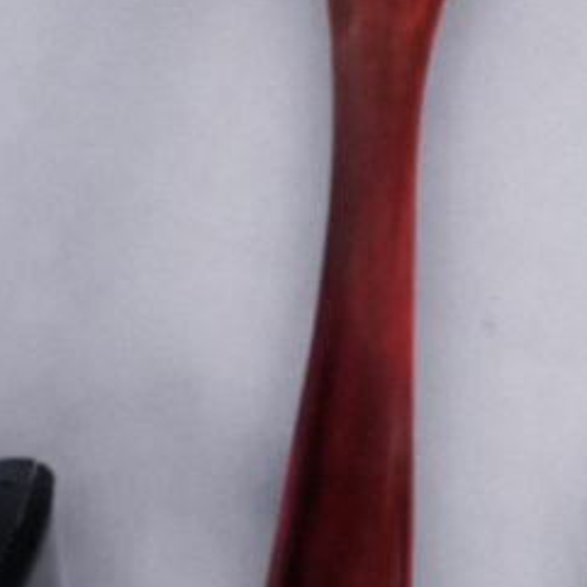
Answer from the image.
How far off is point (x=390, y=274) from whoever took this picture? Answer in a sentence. Along the camera's viewing axis, point (x=390, y=274) is 111 mm out.
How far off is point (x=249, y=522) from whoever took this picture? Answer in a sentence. Along the camera's viewing axis, point (x=249, y=522) is 124 mm out.
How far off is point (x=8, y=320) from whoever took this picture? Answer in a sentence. Along the camera's viewing axis, point (x=8, y=320) is 127 mm out.
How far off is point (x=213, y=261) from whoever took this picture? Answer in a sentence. Along the camera's viewing axis, point (x=213, y=261) is 128 mm out.
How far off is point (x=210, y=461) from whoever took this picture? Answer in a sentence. Along the camera's viewing axis, point (x=210, y=461) is 125 mm out.
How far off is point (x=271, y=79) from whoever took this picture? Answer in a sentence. Along the camera's viewing axis, point (x=271, y=79) is 131 mm out.
